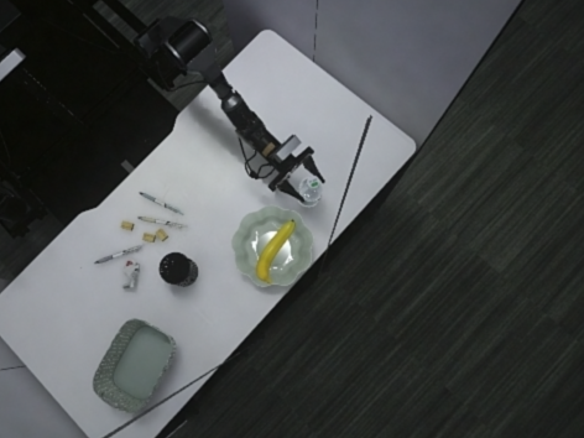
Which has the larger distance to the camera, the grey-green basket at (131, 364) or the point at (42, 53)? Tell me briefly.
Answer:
That's the point at (42, 53).
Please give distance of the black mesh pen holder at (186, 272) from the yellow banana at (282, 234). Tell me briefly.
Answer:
Just about 29 cm.
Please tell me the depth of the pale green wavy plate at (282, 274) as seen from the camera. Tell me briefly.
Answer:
The camera is 126 cm from the pale green wavy plate at (282, 274).
